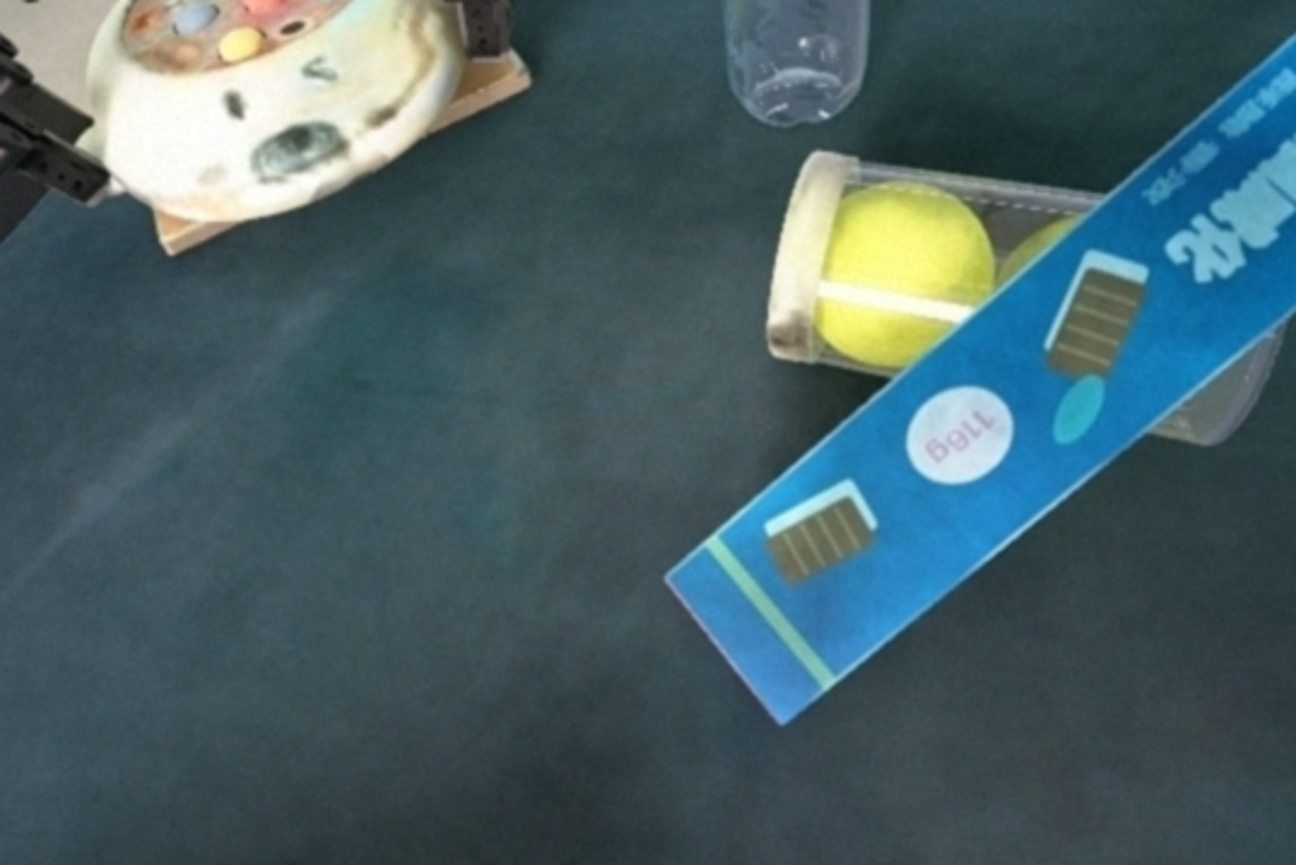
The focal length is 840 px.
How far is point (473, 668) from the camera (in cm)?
28.2
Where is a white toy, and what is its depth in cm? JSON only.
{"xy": [225, 75], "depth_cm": 37.3}
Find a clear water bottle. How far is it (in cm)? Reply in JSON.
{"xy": [810, 46], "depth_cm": 35.3}
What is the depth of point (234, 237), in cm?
42.9
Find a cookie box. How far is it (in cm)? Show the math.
Pixel: (974, 439)
Endpoints: (1004, 282), (1138, 438)
Size in the image = √((1138 - 1004)² + (438 - 282)²) = 206 px
Physical size ≈ 4.7 cm
Depth = focal length × physical size / size in the image = 840 × 4.7 / 206 = 19.2 cm
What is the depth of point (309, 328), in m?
0.383
